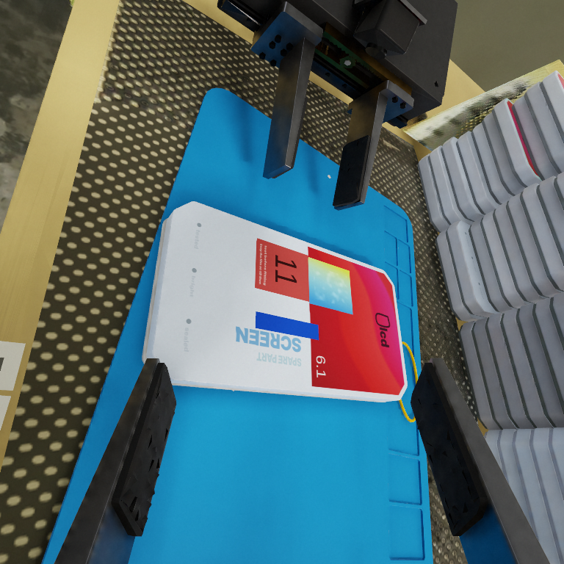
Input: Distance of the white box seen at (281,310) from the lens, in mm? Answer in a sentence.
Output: The z-distance from the camera to the white box seen at (281,310) is 198 millimeters.
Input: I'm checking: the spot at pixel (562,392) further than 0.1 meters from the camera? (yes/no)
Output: Yes
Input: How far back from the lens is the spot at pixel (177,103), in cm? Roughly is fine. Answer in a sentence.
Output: The estimated depth of the spot at pixel (177,103) from the camera is 23 centimeters.
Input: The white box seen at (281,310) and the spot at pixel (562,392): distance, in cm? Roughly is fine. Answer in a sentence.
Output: A string stretched from the white box seen at (281,310) to the spot at pixel (562,392) would measure 20 centimeters.
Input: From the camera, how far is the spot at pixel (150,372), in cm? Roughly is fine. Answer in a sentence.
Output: The camera sees the spot at pixel (150,372) at a depth of 12 centimeters.
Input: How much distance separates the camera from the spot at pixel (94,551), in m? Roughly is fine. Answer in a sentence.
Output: The depth of the spot at pixel (94,551) is 0.08 meters.
